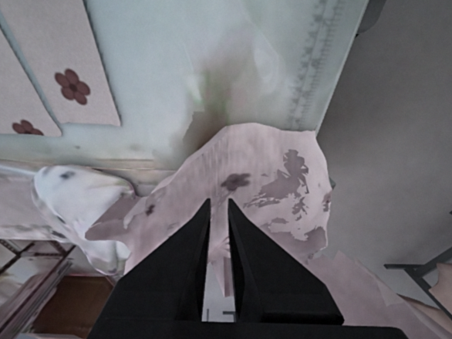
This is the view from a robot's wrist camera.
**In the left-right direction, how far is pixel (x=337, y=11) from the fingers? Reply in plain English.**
Estimate: 0.090 metres right.

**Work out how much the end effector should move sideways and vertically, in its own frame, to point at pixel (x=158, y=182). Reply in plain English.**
It's 0.083 metres left and 0.033 metres down.

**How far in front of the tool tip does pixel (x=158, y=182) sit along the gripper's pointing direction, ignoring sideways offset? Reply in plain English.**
0.077 metres ahead.

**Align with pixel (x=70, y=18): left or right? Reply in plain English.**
From what I can see, left.

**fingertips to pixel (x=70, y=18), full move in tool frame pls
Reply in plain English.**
It's 0.117 metres left, 0.130 metres up and 0.061 metres forward in the gripper's frame.

